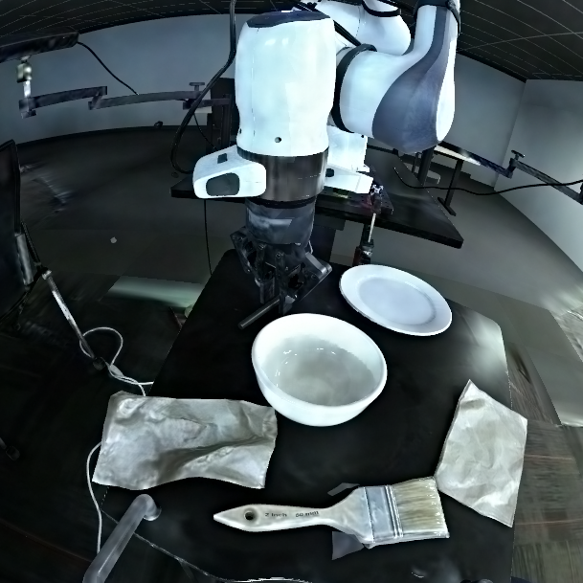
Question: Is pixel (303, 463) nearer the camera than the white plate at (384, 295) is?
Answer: yes

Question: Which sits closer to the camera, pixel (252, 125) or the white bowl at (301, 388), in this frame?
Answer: pixel (252, 125)

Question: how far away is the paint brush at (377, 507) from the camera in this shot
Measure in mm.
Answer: 243

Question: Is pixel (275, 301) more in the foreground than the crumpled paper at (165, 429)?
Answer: no

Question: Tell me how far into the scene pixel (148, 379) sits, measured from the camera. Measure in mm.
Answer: 1223

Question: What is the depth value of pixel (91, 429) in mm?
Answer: 992

